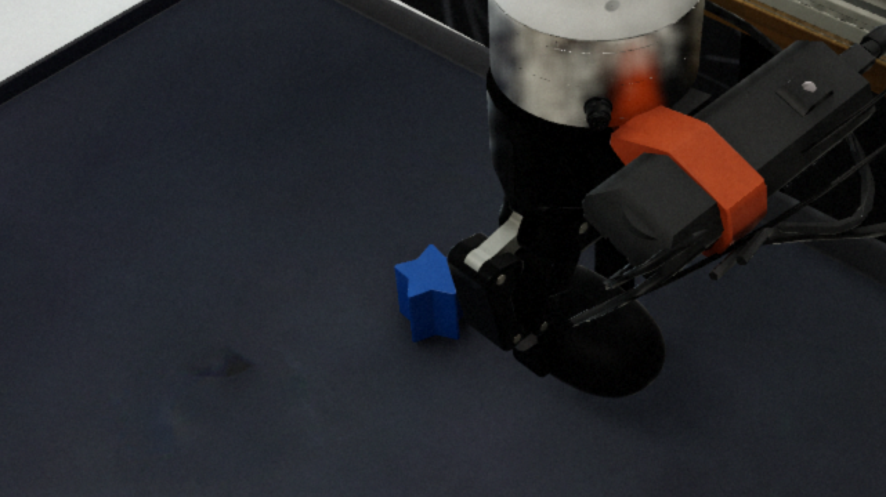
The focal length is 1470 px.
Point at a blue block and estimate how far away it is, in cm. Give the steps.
Location: (418, 282)
Edges: (415, 259), (438, 335)
Span in pixels = sqrt((438 - 415)**2 + (335 - 259)**2) = 79 px
True span ~ 4.7 cm
Distance from the camera = focal length * true span / span in pixels = 1470 * 4.7 / 79 = 87.5 cm
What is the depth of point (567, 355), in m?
0.718
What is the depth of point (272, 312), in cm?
90.0
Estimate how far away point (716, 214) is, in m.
0.566
